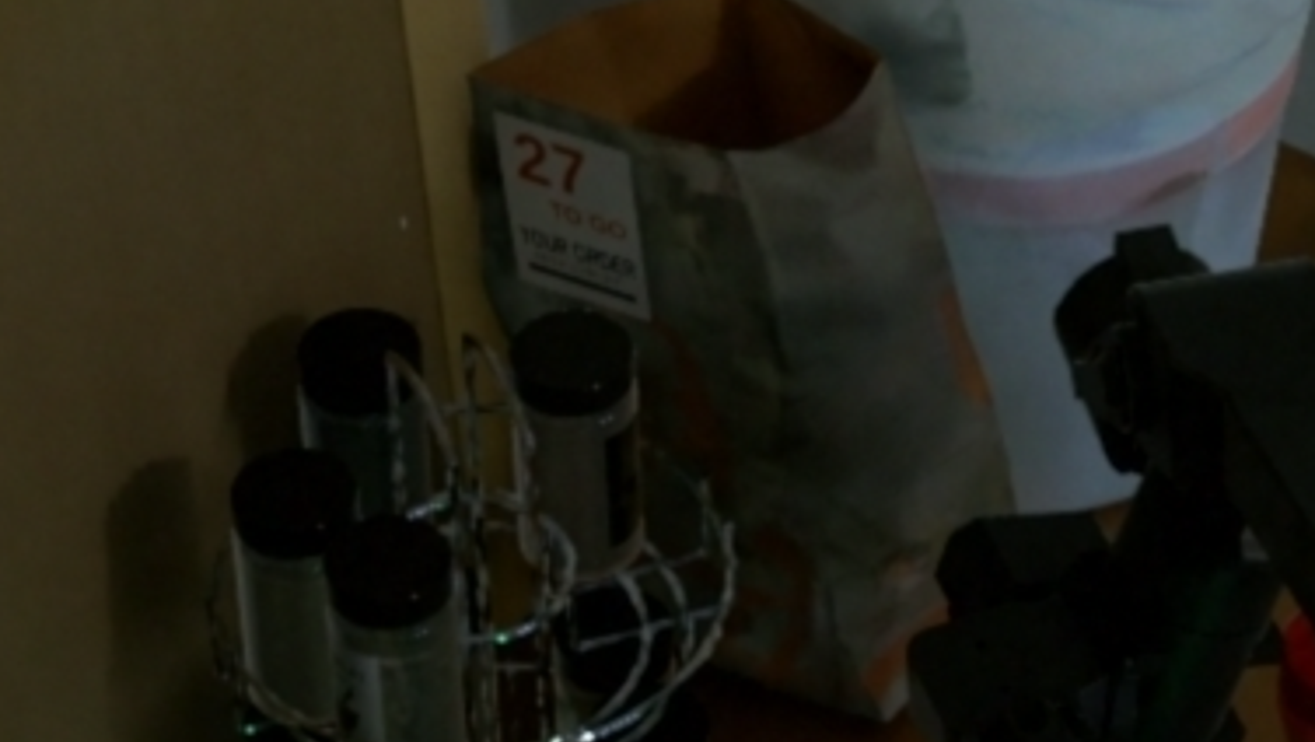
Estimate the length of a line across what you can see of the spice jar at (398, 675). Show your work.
True size ≈ 4.2 cm
Endpoints: (332, 680), (461, 671)
Apparent size = √((461 − 332)² + (680 − 671)²) = 129 px
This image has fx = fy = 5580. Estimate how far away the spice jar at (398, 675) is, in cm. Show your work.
Depth = focal length × true size / apparent size = 5580 × 4.2 / 129 = 181.7 cm
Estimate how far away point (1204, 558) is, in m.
1.785
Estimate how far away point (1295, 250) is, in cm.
226.5
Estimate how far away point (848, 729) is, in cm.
206.9
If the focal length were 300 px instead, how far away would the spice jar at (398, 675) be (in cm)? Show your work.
Depth = focal length × true size / apparent size = 300 × 4.2 / 129 = 9.8 cm
